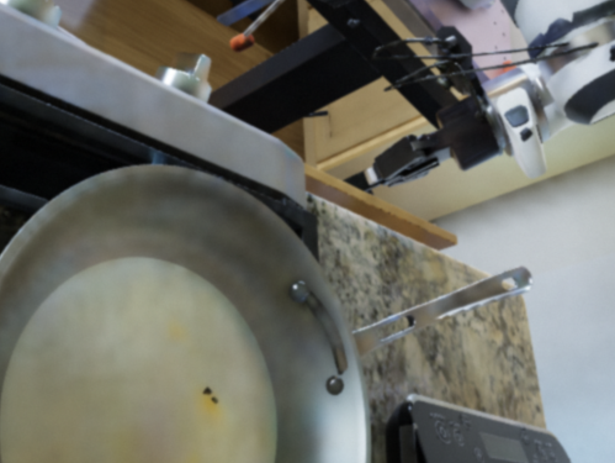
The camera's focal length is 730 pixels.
How far from the camera would you say the silver frying pan at 137,446 is, in millimeters?
404
Quick one: depth of the spot at 581,250, in millimeters?
2057
What distance is the stove knob at 192,73 from the camera at, in millimeters?
542
Find the distance between the spot at 226,331 and the spot at 116,329. Measure in millimeters.
82
